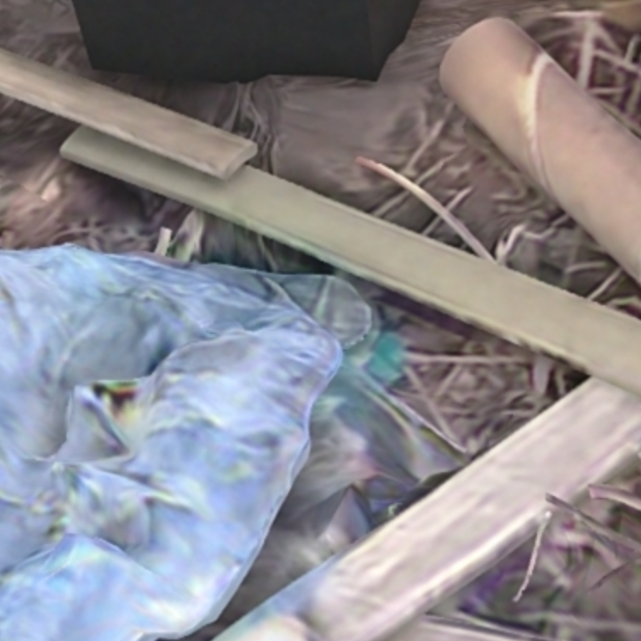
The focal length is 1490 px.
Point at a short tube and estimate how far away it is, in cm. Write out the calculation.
Position in the image: (629, 200)
Edges: (546, 194), (614, 117)
Size in pixels = √((614 − 546)² + (194 − 117)²) = 103 px
Physical size ≈ 3.8 cm
Distance = focal length × physical size ÷ size in pixels = 1490 × 3.8 ÷ 103 = 55.0 cm
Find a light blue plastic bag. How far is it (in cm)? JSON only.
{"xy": [115, 425], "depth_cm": 49.5}
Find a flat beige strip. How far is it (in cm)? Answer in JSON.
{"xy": [5, 65], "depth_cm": 67.1}
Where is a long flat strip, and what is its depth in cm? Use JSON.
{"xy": [532, 316], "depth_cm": 51.9}
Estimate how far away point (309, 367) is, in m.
0.48
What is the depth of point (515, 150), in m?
0.58
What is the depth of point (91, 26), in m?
0.69
